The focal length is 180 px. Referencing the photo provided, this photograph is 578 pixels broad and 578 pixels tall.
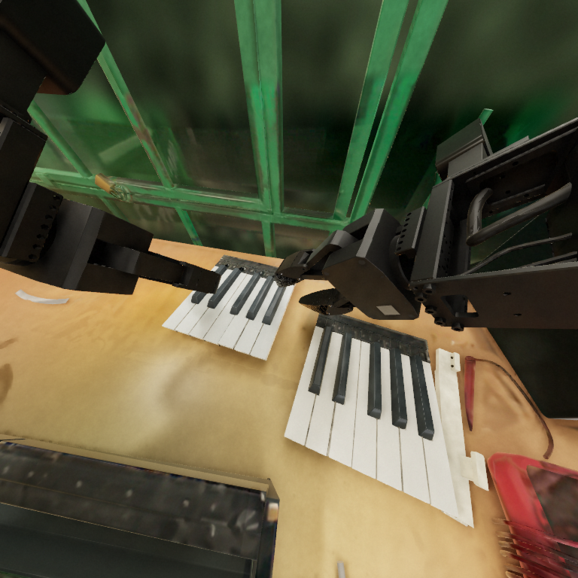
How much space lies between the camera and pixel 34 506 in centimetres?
14.2

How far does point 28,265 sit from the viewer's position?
0.11 m

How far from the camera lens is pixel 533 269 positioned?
62 millimetres

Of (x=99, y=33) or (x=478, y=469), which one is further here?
(x=478, y=469)

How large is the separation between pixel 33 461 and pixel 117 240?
21.5 cm

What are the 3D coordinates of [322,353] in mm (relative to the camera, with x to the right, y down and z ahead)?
(45, 87, 239)

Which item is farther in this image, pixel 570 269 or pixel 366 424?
pixel 366 424

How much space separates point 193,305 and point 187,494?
0.21 metres

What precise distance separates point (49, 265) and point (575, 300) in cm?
25.3

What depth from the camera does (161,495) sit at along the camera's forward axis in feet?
0.47

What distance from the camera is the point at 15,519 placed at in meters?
0.16

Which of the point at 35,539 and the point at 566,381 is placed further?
the point at 566,381

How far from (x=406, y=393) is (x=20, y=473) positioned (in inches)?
15.05

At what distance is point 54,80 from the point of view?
9.5 cm

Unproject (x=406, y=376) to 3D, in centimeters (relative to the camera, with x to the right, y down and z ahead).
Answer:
(15.5, 11.6, 23.3)

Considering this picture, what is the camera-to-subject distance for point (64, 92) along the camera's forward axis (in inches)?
3.93

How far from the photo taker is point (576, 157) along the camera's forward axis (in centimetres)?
8.1
